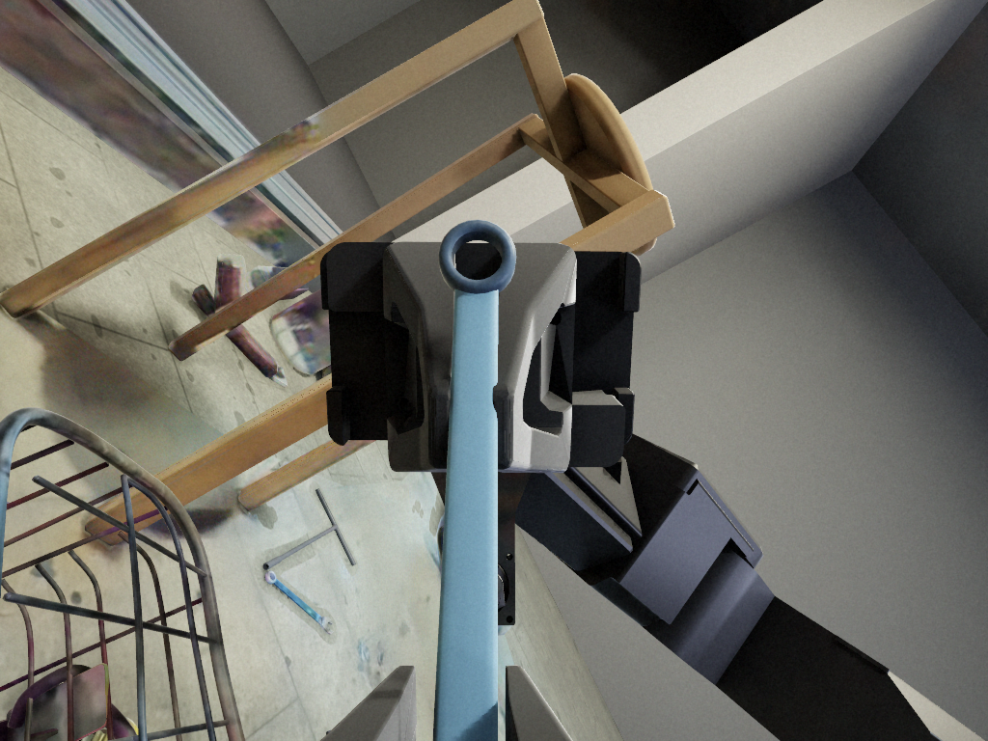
In a straight line, how far is the wire basket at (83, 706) from the fingertips? No need to be exact. Roughly 37 centimetres
